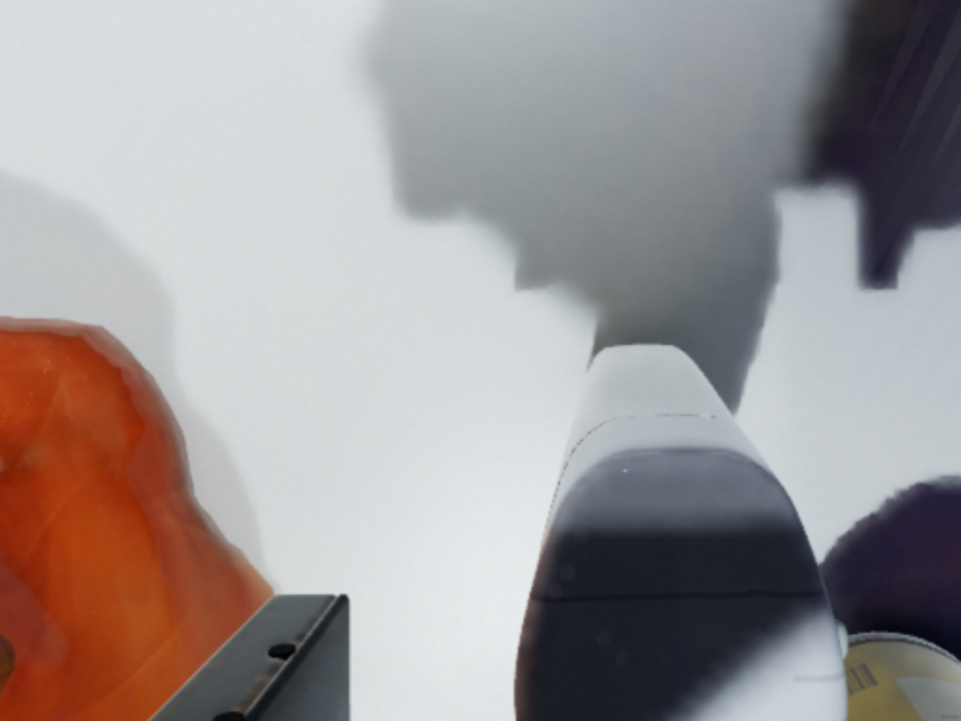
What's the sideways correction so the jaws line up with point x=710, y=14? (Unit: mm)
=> right by 15 mm
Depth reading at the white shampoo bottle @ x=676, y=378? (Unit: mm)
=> 142 mm
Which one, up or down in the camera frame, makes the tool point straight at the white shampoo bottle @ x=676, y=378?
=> up
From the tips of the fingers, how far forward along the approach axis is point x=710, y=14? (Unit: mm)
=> 114 mm
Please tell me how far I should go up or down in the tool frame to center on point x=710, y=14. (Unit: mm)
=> up by 90 mm
